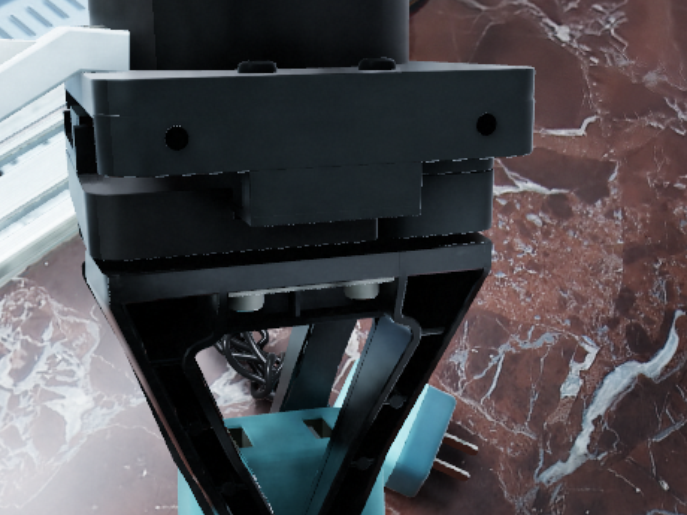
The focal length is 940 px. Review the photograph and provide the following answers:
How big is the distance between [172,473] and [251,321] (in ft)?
0.753

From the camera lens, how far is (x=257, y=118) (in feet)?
0.418

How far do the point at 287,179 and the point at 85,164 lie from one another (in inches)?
1.77

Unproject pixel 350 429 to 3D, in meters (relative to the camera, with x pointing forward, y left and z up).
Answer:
(0.174, -0.001, -0.032)

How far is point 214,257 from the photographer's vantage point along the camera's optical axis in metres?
0.150

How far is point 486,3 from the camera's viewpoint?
1.911ft

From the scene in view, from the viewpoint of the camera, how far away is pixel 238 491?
175mm

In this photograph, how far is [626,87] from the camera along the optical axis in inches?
22.00

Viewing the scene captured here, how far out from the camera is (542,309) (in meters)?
0.452

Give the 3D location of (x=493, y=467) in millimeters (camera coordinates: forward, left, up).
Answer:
(397, -64, -90)

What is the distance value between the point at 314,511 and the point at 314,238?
5.9 cm

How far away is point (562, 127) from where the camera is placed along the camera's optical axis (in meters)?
0.529

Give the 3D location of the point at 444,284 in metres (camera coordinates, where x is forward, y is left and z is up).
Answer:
(0.170, -0.018, -0.005)

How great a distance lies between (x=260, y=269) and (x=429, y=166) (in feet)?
0.105

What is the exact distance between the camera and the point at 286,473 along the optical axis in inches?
7.18

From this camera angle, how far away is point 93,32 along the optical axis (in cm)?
14.3

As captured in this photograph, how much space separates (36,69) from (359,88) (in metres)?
0.049
